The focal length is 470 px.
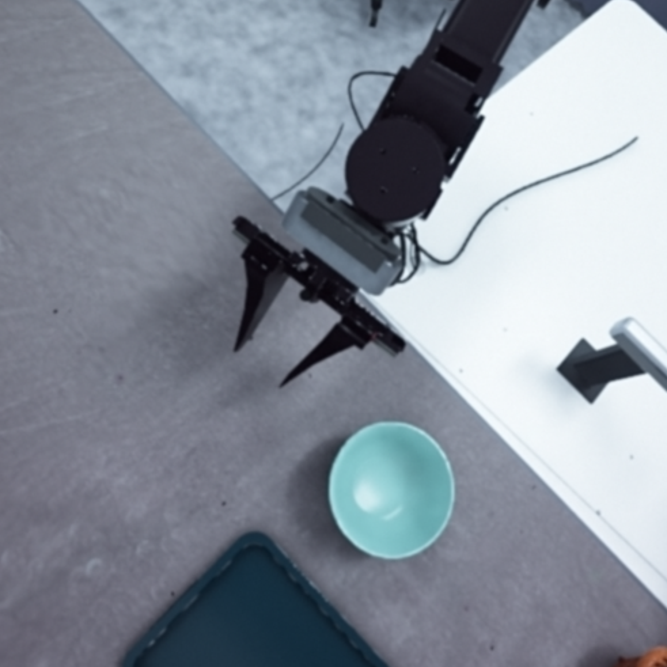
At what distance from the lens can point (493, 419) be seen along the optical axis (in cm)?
53.7

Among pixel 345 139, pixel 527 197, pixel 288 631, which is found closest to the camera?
pixel 288 631

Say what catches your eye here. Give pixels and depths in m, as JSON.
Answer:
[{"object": "teal green bowl", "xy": [408, 493], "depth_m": 0.488}]

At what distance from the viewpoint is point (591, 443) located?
54.3cm

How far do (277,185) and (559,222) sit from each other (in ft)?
3.21

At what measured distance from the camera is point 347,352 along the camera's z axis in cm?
52.7

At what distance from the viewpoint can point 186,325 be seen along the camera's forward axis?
1.666ft

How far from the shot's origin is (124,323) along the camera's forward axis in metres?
0.50

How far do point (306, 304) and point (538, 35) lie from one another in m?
1.85

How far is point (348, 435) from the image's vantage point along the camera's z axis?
503mm

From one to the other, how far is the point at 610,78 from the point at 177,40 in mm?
1331

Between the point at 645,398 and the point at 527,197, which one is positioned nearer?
the point at 645,398

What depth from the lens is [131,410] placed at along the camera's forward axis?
0.48 metres

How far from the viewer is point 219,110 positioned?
145.9cm

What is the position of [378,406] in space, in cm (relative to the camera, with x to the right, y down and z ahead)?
(5.0, 8.0, 51.6)

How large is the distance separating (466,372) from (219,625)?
0.35 metres

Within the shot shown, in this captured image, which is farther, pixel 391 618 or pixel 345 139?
pixel 345 139

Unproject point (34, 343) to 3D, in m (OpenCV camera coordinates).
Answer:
(-0.294, 0.009, 0.481)
